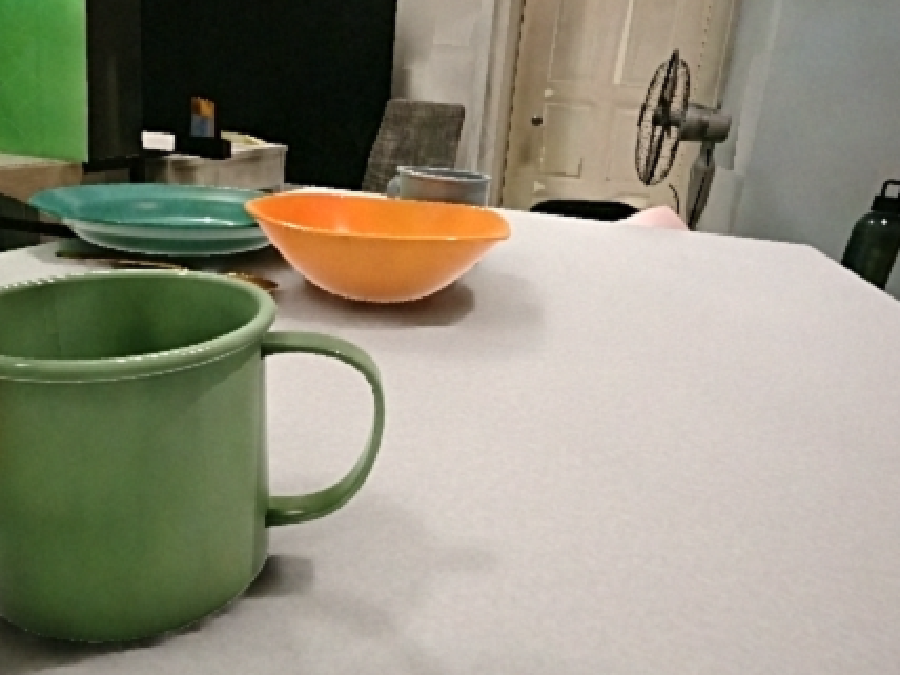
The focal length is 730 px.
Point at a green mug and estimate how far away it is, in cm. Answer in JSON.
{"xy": [133, 451], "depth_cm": 17.3}
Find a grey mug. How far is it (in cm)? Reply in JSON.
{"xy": [457, 181], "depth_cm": 63.8}
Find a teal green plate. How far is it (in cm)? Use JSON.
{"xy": [141, 213], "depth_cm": 73.8}
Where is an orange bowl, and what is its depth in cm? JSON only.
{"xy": [360, 240], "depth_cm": 46.5}
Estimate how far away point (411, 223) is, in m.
0.632
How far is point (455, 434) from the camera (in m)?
0.330
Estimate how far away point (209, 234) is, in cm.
57.9
